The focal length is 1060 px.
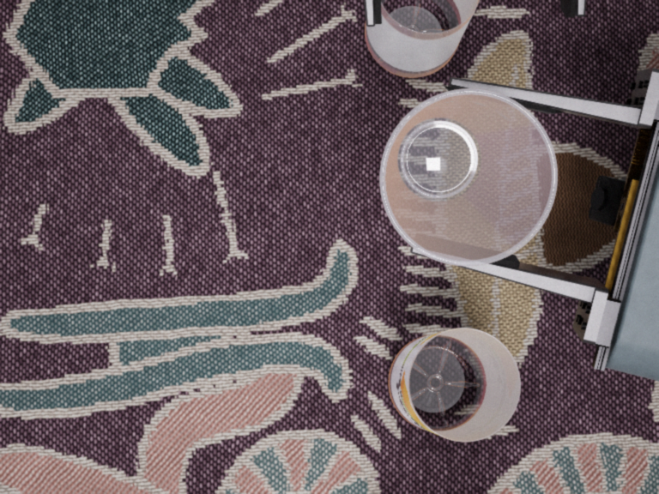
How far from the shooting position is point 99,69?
669 millimetres

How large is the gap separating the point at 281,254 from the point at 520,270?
0.20m

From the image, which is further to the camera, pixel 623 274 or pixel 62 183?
pixel 62 183

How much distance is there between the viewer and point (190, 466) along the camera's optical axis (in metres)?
0.64

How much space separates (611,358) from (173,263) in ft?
0.91

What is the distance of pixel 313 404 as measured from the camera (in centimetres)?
64.9

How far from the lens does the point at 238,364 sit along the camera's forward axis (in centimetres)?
65.1

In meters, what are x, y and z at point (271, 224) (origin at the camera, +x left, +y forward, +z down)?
(0.036, 0.662, -0.014)

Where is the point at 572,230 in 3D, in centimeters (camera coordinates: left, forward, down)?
(-15.3, 66.7, -1.1)

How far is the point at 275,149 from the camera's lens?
26.31 inches

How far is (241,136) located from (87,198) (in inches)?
4.07

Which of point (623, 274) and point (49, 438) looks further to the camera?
point (49, 438)

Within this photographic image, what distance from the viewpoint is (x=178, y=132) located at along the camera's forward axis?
2.183 feet

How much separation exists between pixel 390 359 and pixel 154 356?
0.14 m

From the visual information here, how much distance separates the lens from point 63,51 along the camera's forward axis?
2.195 ft

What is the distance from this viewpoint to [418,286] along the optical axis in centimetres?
66.0

